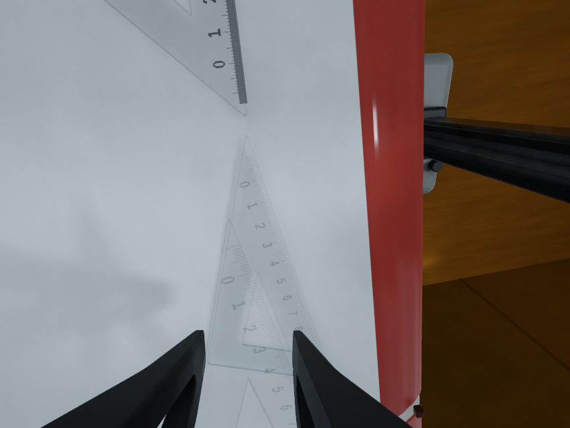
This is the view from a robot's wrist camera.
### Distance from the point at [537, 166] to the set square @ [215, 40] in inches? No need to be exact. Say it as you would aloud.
twenty-five inches

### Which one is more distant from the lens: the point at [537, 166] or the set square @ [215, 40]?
the point at [537, 166]

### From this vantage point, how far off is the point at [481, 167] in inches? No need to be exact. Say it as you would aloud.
twenty-six inches

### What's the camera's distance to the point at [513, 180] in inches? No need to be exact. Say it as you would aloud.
twenty-three inches

